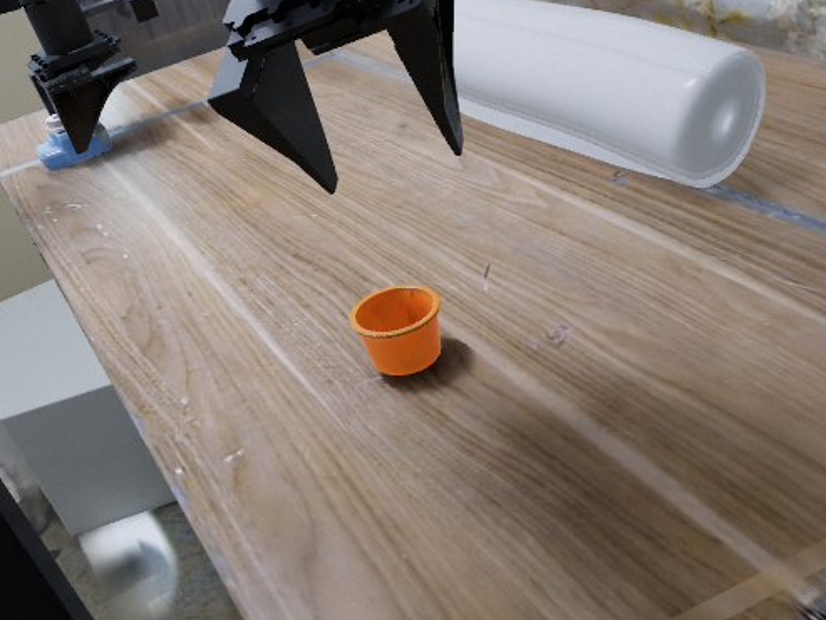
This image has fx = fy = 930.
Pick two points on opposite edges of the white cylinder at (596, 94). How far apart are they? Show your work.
True size ≈ 11.9 cm
Endpoints: (579, 153), (619, 15)
Size in pixels = √((619 - 579)² + (153 - 15)²) = 144 px
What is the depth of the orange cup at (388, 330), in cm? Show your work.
True size ≈ 5.6 cm
Endpoints: (353, 330), (438, 330)
Size in pixels = 438 - 353 = 85 px
Distance from the camera = focal length × true size / size in pixels = 930 × 5.6 / 85 = 61.3 cm
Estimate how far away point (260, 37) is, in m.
0.425
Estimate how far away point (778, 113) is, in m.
0.843
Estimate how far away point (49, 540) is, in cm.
192.6
